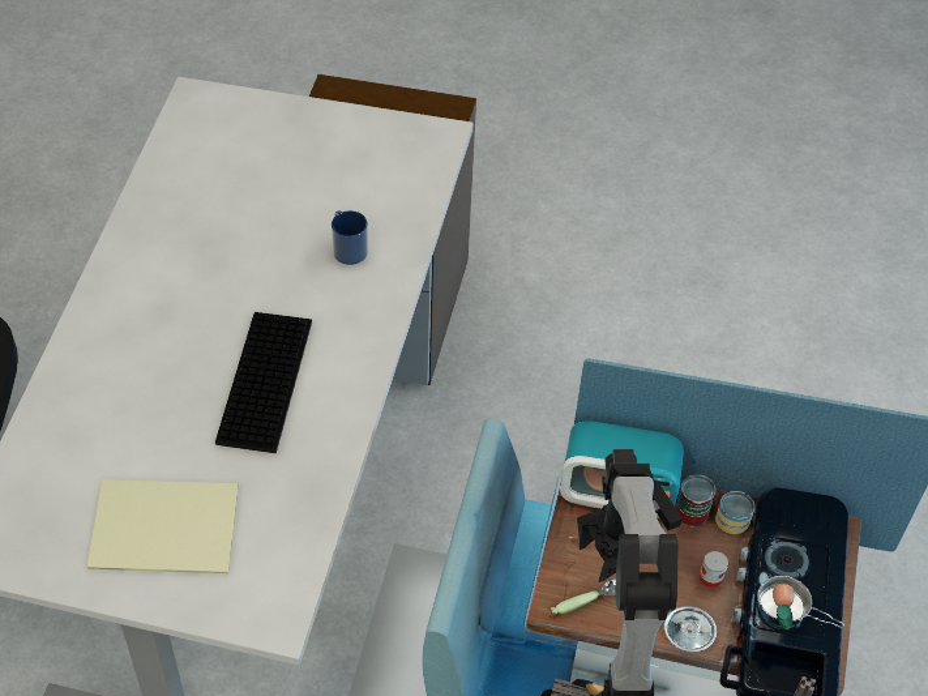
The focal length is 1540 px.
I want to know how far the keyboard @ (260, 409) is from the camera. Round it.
The keyboard @ (260, 409) sits about 10 feet away.
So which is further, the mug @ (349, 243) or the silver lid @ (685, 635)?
I think the mug.
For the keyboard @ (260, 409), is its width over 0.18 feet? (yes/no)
Yes.
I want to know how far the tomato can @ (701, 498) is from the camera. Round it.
Depth: 10 feet.
